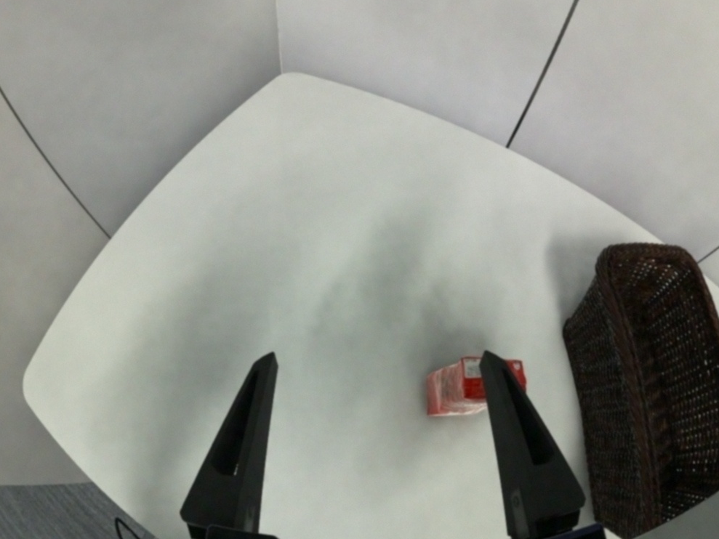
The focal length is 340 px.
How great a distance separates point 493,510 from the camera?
23.2cm

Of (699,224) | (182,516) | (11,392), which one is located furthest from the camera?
(699,224)

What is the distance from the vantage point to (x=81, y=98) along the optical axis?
0.219m

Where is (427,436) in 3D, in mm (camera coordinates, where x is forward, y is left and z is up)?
(263, -57, -141)

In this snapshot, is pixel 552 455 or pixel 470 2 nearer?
pixel 552 455

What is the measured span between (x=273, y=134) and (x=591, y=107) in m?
0.409

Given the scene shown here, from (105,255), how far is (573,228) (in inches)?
22.43

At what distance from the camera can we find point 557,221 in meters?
0.384

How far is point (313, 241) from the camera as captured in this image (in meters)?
0.342

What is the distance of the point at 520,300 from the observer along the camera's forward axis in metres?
0.328

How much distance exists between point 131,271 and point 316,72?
41.4 centimetres

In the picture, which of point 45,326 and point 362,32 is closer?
point 45,326

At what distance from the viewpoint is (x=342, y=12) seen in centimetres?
38.5

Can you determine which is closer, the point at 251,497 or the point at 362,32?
the point at 251,497

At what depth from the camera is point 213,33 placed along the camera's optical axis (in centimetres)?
33.6

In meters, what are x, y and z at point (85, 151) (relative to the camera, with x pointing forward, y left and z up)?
(0.253, 0.275, 0.119)

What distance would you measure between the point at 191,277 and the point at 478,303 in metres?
0.286

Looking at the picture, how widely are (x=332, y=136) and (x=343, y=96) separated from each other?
0.309 ft

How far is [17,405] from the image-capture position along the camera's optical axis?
9.64 inches

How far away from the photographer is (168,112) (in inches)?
13.44

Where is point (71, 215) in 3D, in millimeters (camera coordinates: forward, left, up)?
(267, 301, 57)

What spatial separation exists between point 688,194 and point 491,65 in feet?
1.104

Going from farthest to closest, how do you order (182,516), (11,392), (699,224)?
1. (699,224)
2. (11,392)
3. (182,516)
